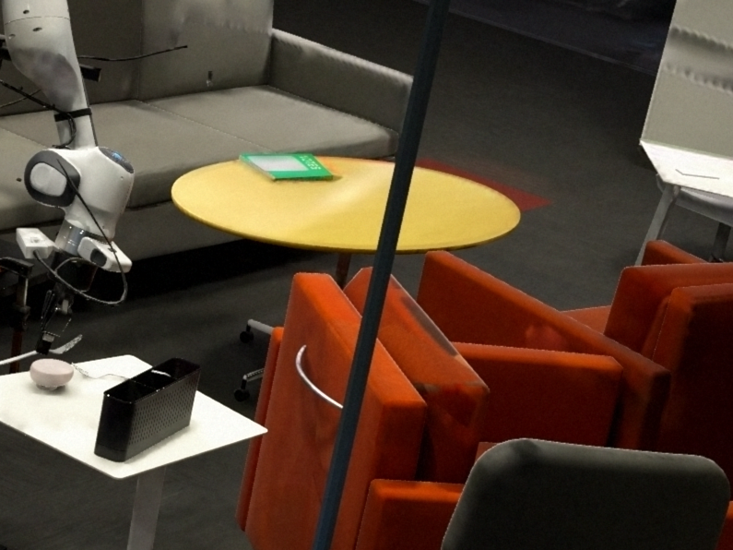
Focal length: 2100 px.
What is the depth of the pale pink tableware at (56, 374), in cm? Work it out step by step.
True size: about 7.7 cm
Edges: (29, 374), (73, 374)
Size in pixels = 73 - 29 = 44 px
Depth = focal length * true size / size in pixels = 2100 * 7.7 / 44 = 367.5 cm
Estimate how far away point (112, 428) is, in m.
3.477
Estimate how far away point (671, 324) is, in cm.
465.5
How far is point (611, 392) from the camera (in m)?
4.658
